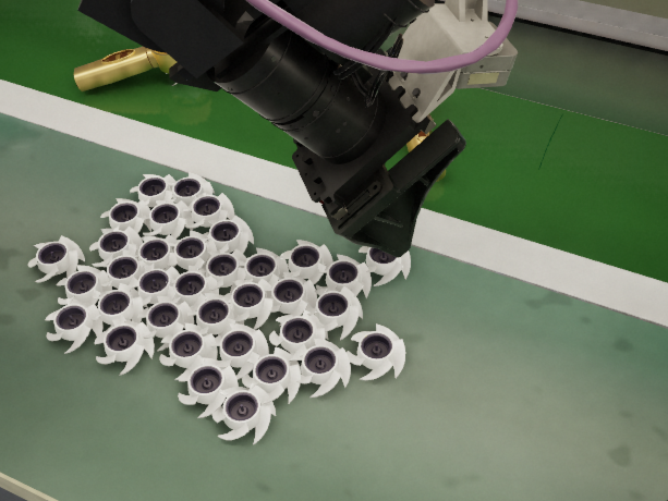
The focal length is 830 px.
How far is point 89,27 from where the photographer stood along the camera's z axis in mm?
899

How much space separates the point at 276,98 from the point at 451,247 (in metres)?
0.249

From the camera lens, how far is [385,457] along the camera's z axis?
0.548 meters

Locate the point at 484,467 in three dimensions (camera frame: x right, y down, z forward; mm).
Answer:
(98, 142, 541)

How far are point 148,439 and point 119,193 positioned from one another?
9.67 inches

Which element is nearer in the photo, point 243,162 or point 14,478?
point 14,478

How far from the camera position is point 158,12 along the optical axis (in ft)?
1.351

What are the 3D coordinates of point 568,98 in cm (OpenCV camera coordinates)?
(22.4, -14.6, 79.1)

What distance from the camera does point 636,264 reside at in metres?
0.656

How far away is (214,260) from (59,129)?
24.5 centimetres

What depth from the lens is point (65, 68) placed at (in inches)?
33.55

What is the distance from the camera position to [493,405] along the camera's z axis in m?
0.571

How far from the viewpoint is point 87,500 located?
0.536 meters

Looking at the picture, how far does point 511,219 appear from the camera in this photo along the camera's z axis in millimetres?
692

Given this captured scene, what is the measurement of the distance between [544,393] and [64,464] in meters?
0.330

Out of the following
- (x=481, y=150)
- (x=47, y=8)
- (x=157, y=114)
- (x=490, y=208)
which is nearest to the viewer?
(x=490, y=208)

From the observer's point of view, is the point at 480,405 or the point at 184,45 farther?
the point at 480,405
